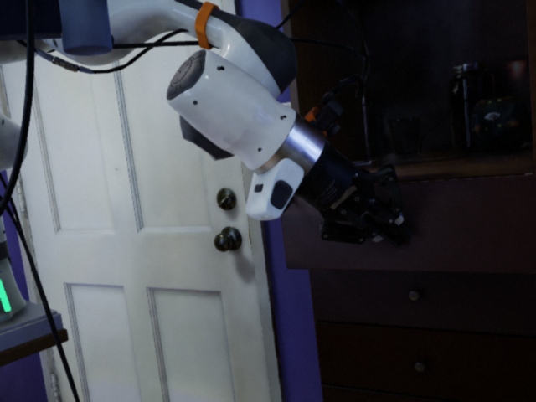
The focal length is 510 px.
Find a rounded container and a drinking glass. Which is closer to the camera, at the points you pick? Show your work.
Rounded container: at (510, 126), depth ≈ 88.9 cm
Drinking glass: at (405, 135), depth ≈ 106.1 cm
Depths: 88.9 < 106.1
Answer: rounded container
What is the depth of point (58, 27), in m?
0.354
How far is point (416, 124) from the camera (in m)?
1.059
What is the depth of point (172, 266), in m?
1.548
